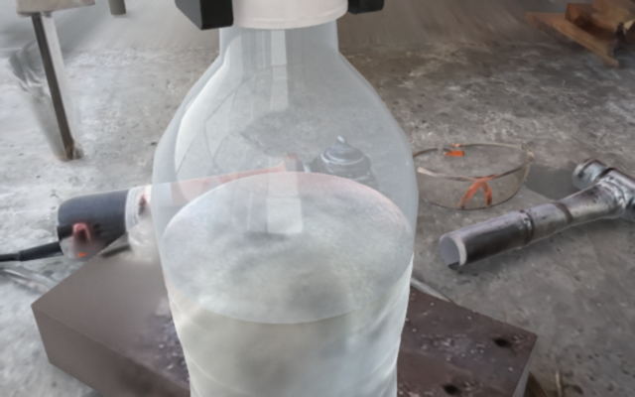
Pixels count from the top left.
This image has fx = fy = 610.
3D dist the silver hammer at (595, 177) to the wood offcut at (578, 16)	55.7 centimeters
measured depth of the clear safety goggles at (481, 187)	59.4 centimeters
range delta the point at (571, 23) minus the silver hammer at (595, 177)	46.7 centimeters
